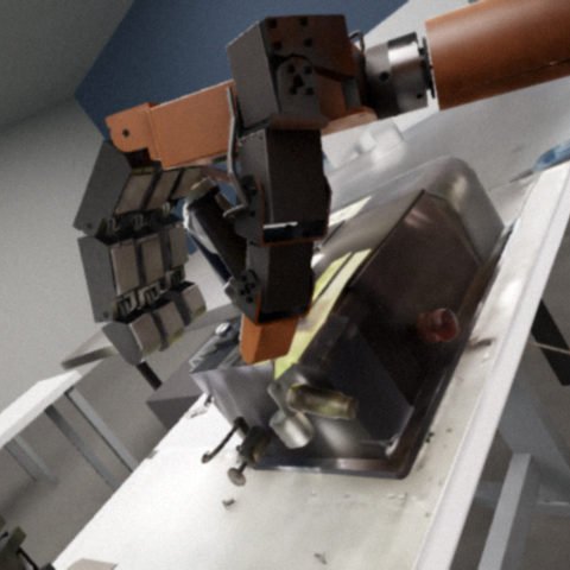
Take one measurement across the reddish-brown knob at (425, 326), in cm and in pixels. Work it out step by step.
Real size ≈ 5.2 cm
Edges: (407, 328), (458, 324)
Size in pixels = √((458 - 407)² + (328 - 324)²) = 51 px
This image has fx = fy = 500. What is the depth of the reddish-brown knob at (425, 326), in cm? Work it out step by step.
Distance from the camera = focal length × real size / size in pixels = 500 × 5.2 / 51 = 51.0 cm
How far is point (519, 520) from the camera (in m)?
0.974
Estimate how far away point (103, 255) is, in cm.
34.1
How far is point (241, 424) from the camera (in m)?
0.551
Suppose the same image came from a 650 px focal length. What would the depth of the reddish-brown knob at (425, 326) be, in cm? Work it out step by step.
Distance from the camera = focal length × real size / size in pixels = 650 × 5.2 / 51 = 66.3 cm
